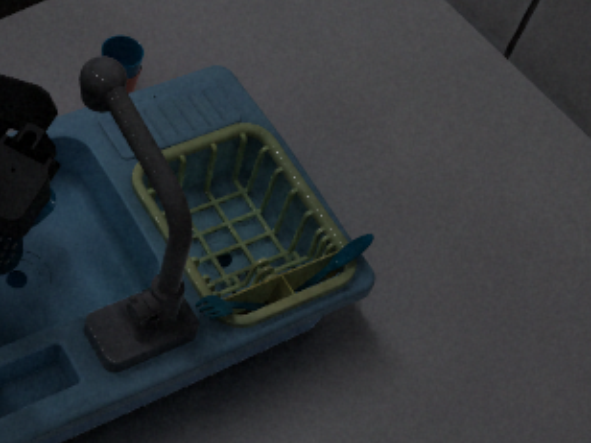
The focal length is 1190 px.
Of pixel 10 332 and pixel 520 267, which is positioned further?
pixel 520 267

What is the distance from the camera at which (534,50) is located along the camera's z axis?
1.310 metres

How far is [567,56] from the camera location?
1.279 metres

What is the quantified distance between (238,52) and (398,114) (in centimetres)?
17.8

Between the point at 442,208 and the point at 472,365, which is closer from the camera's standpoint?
the point at 472,365

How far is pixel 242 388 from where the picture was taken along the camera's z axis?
3.401 ft

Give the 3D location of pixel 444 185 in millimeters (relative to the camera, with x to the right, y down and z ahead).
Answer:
(148, -36, 1219)

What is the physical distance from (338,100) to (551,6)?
0.773ft

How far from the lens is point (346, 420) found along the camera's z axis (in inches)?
41.02

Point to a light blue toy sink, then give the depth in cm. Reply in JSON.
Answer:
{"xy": [56, 361], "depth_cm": 93.1}

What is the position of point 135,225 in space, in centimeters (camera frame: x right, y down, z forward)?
(-13.4, 0.3, 99.5)

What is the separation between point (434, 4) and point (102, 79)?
0.633 meters

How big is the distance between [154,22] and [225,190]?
25.4 cm

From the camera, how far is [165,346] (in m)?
0.921

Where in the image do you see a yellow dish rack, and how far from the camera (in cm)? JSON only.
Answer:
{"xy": [283, 288], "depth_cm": 99.2}

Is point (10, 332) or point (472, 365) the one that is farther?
point (472, 365)

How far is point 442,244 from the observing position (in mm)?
1176

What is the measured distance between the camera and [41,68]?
1.190 meters

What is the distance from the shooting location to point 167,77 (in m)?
1.220
